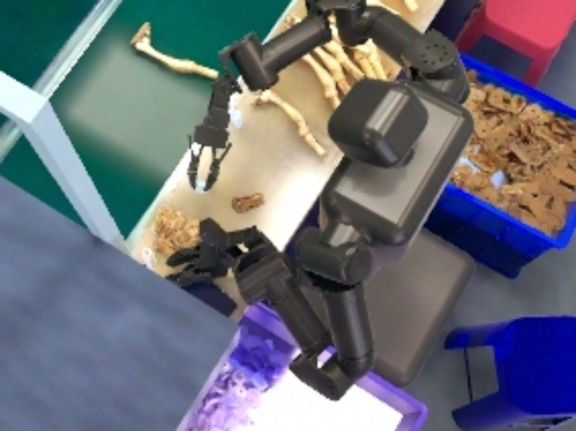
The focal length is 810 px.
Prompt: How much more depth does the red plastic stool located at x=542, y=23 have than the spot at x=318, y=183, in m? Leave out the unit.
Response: 0.5

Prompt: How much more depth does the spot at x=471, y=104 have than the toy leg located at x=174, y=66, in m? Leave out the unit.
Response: 0.4

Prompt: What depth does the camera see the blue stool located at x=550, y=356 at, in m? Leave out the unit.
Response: 2.3

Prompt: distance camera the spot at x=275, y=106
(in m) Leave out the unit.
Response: 2.1

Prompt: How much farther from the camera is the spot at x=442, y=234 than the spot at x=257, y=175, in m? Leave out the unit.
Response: 0.7

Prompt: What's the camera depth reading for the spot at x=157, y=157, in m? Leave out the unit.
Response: 2.0

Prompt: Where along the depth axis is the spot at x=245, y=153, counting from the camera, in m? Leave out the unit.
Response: 2.1

